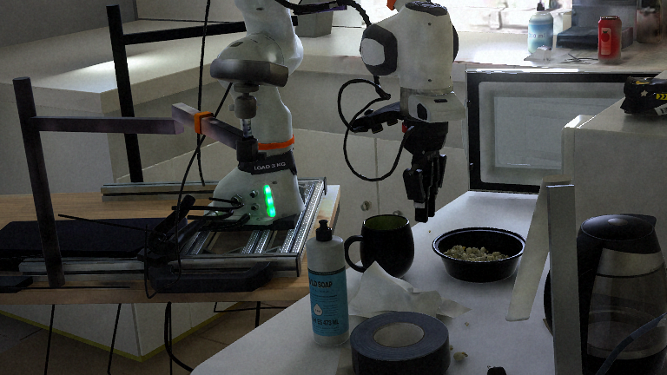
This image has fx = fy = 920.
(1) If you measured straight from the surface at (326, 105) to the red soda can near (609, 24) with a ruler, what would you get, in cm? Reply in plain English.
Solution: Measured point to point, the surface at (326, 105) and the red soda can near (609, 24) are 98 cm apart.
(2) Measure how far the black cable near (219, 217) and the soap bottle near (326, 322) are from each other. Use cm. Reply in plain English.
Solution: Measured point to point, the black cable near (219, 217) and the soap bottle near (326, 322) are 38 cm apart.
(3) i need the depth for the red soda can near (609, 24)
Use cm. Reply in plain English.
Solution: From the viewpoint of this photo, the red soda can near (609, 24) is 257 cm away.
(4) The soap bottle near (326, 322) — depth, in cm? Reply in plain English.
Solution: Measured from the camera, the soap bottle near (326, 322) is 150 cm away.
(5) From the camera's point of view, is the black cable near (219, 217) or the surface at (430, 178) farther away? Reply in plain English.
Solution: Of the surface at (430, 178) and the black cable near (219, 217), the more distant from the viewpoint is the black cable near (219, 217).
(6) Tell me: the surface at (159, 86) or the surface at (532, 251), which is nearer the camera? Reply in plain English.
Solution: In the comparison between the surface at (159, 86) and the surface at (532, 251), the closer to the camera is the surface at (532, 251).
